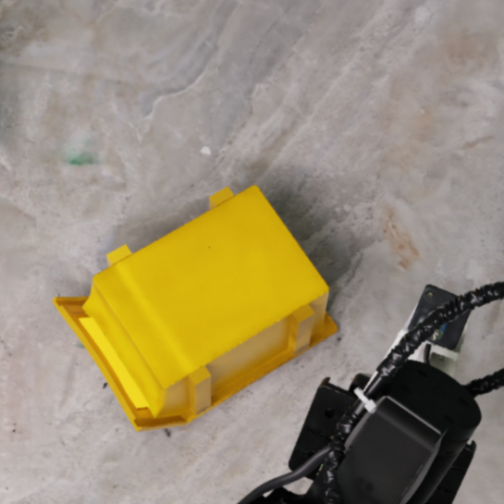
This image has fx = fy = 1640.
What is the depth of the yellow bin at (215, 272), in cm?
119.3
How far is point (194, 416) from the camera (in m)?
1.226
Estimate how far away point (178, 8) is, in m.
1.365
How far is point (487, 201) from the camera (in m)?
1.300
